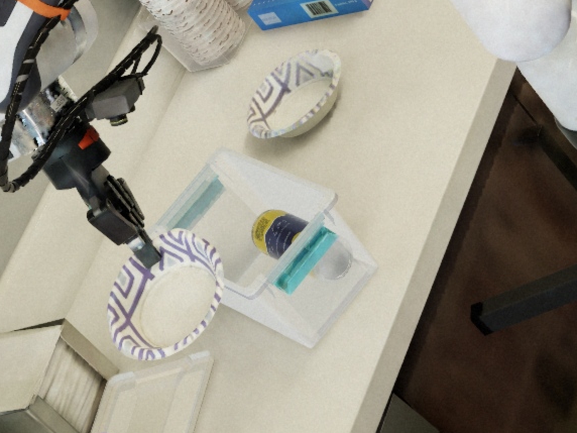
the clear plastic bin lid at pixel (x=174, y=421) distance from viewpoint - 2.67 meters
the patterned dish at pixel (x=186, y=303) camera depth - 2.47 meters
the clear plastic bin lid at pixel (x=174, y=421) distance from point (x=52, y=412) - 0.15 meters
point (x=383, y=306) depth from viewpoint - 2.58 meters
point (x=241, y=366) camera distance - 2.67 meters
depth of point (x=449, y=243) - 2.68 meters
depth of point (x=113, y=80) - 2.45 meters
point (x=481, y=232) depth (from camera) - 2.73 meters
